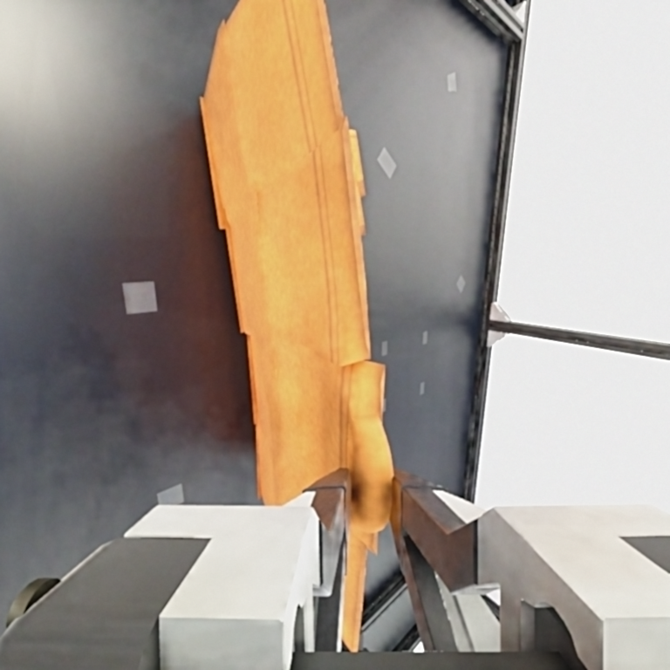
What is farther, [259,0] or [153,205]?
[153,205]

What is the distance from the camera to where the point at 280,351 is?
172mm

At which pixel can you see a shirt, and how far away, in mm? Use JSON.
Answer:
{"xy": [274, 231], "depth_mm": 166}

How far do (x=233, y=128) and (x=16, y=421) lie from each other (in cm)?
22.1

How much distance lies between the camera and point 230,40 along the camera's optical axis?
6.35 inches

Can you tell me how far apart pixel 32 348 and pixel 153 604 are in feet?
0.79

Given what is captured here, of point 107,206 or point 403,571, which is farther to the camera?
point 107,206

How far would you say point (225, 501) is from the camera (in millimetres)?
308

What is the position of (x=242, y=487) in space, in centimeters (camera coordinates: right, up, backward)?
(-9.1, -14.9, -31.7)

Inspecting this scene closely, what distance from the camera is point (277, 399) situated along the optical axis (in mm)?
187

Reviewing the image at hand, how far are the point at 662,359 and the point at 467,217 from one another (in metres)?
0.31

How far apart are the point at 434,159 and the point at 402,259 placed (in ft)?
0.45

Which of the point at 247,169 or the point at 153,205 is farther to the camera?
the point at 153,205

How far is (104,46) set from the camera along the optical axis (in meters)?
0.20

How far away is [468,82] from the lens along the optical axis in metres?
0.43

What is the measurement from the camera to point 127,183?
8.51 inches

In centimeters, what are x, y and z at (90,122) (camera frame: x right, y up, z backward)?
(-15.0, 13.0, -19.9)

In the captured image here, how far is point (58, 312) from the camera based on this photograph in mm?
205
